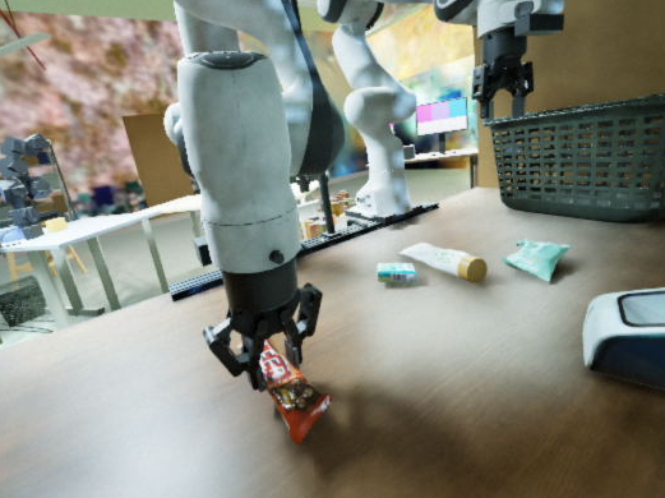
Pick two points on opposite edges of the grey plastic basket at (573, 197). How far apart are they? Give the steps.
True span ≈ 27.6 cm
Edges: (612, 102), (630, 223)
Apparent span = √((630 − 612)² + (223 − 102)²) = 122 px
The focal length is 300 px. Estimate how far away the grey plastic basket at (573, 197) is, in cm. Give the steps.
Distance = focal length × true span ÷ apparent span = 300 × 27.6 ÷ 122 = 67.9 cm
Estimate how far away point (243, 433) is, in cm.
32.3
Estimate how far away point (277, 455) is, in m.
0.29
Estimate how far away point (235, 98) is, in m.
0.21
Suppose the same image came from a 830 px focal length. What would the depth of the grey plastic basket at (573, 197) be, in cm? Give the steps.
Distance = focal length × true span ÷ apparent span = 830 × 27.6 ÷ 122 = 187.8 cm
